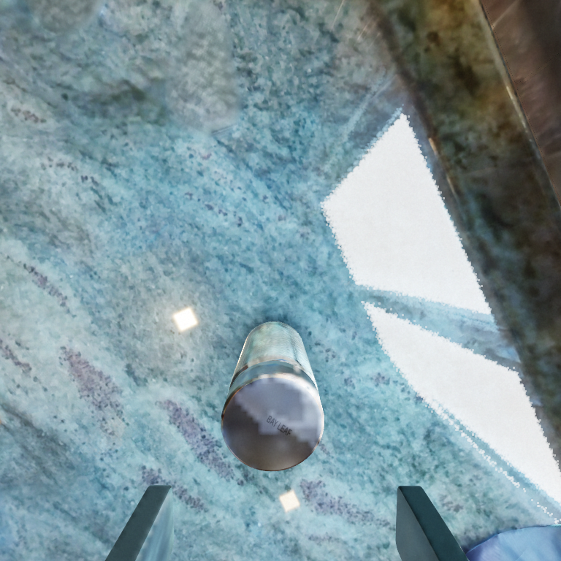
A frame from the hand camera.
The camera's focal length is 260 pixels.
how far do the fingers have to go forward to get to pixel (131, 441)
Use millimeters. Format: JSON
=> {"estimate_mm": 112}
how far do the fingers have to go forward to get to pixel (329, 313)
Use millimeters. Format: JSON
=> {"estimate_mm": 116}
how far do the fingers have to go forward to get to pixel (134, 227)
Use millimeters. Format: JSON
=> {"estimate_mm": 113}
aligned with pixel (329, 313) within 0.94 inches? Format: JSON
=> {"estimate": false}
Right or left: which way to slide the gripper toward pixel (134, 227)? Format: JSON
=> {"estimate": "left"}
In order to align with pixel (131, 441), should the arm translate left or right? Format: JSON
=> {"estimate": "left"}
